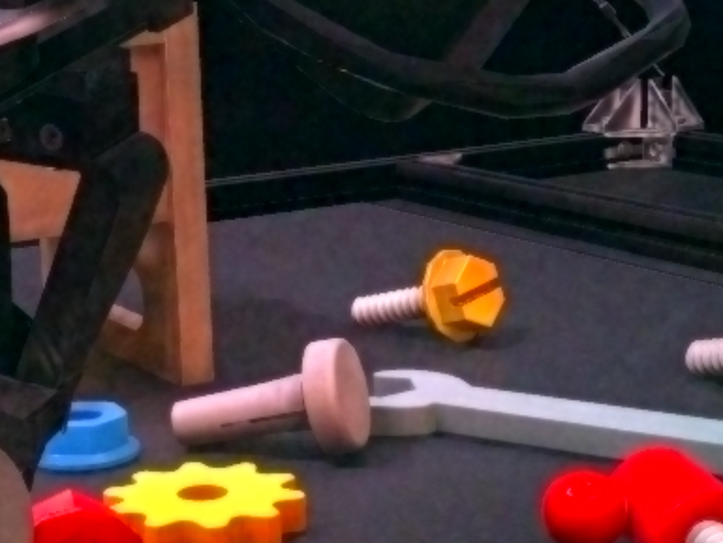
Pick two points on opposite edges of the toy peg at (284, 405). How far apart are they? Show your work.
Actual span ~ 5.9 cm
Endpoints: (173, 426), (368, 390)
Apparent span = sqrt((368 - 173)**2 + (426 - 390)**2) = 198 px
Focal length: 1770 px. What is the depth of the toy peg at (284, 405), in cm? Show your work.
Distance from the camera = focal length * actual span / apparent span = 1770 * 5.9 / 198 = 52.7 cm
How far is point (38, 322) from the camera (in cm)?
35.6
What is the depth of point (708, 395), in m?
0.56
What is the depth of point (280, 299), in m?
0.73
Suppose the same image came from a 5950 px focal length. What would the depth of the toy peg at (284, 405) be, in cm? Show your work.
Distance from the camera = focal length * actual span / apparent span = 5950 * 5.9 / 198 = 177.3 cm
